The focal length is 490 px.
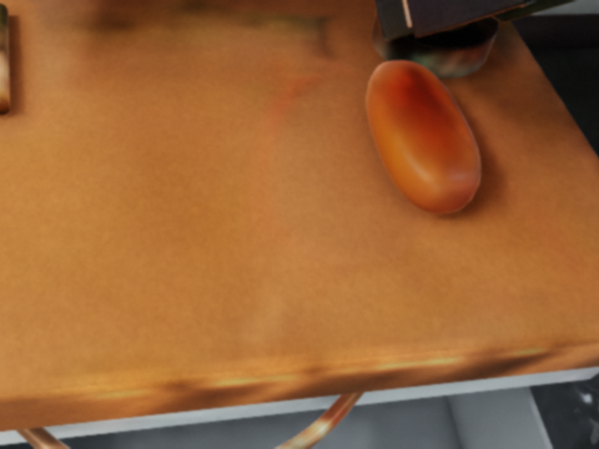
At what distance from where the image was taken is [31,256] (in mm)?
184

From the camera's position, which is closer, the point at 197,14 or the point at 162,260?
the point at 162,260

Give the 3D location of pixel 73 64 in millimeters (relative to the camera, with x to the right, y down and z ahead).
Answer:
(-114, -81, 252)

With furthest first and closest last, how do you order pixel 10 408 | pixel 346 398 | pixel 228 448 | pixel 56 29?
pixel 228 448 → pixel 56 29 → pixel 346 398 → pixel 10 408

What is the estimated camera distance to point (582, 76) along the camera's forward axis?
1.198 metres

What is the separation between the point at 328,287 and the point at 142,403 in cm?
7.7

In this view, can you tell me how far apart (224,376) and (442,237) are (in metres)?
0.100

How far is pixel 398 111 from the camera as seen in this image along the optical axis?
0.691 ft

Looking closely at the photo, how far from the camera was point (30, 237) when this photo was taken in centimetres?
18.9

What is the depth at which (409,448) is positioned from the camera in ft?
1.126

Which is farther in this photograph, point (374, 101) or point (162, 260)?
point (374, 101)

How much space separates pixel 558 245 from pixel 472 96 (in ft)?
0.306

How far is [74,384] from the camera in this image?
0.158 meters

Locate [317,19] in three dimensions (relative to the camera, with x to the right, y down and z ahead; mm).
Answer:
(11, -120, 287)

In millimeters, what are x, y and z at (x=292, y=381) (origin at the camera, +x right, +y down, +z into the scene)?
(-2, 55, 173)

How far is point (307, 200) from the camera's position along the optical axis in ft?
0.674

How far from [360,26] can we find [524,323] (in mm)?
191

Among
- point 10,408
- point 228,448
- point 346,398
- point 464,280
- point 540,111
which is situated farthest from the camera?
point 228,448

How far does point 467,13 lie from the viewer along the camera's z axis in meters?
0.170

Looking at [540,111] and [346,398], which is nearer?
[346,398]

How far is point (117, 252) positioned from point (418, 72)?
6.01 inches

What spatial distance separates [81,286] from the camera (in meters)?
0.178

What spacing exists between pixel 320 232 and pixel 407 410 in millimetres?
222
